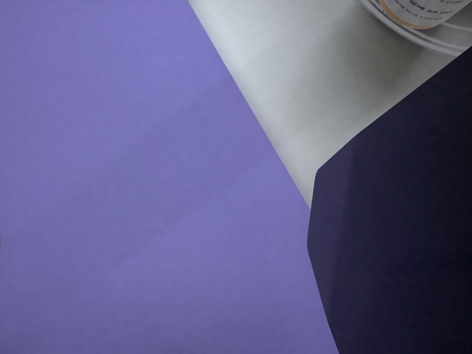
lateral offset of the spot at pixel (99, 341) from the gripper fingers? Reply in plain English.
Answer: Something like 1.5cm left.
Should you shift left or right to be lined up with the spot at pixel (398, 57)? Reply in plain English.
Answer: Right, judging by the image.
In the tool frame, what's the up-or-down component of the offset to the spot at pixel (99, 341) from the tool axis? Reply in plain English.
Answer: A correction of 8.4cm down.
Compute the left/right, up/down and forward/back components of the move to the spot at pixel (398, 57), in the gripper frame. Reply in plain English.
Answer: It's 6.8cm right, 3.0cm down and 11.9cm forward in the gripper's frame.
